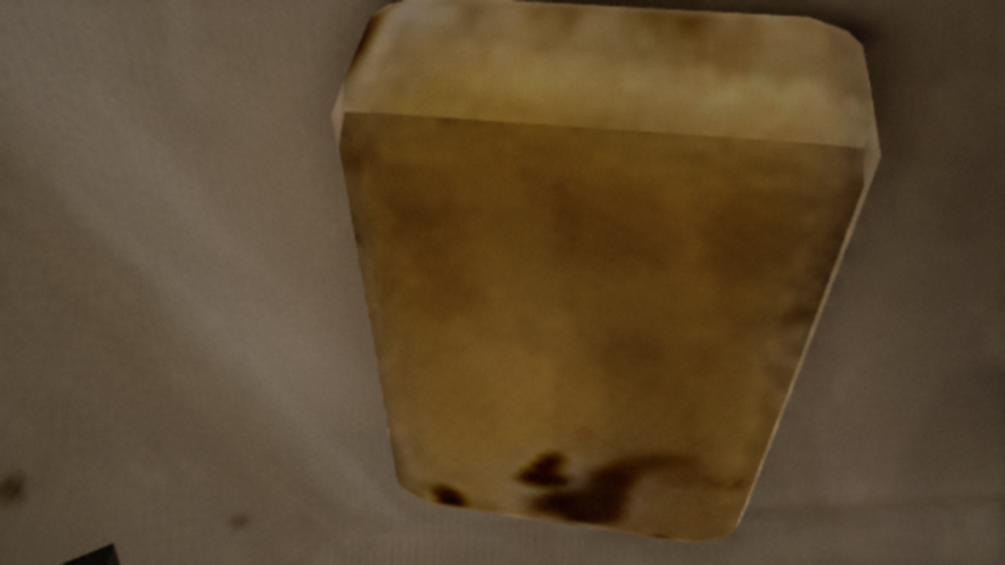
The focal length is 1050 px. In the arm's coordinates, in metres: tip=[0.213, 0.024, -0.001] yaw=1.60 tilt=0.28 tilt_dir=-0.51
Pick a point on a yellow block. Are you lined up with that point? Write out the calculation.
Yellow block: at (522, 272)
Going straight down, the gripper lands at: (604, 364)
Error right in the picture ≈ -0.011 m
Error up in the picture ≈ 0.014 m
Picture right, in the arm's axes = (cos(yaw), sin(yaw)) = (cos(1.60), sin(1.60)) = (-0.029, 1.000)
Picture up, in the arm's axes = (-sin(yaw), cos(yaw)) = (-1.000, -0.029)
Move = error right × picture right + error up × picture up = -0.011 × (-0.029, 1.000) + 0.014 × (-1.000, -0.029) = (-0.014, -0.011) m
New position = tip + move = (0.213, 0.024) + (-0.014, -0.011) = (0.199, 0.013) m
Length of the move = √((-0.014)² + (-0.011)²) = 0.018 m
Lined up (within 0.02 m)? 0.018 < 0.02, so yes
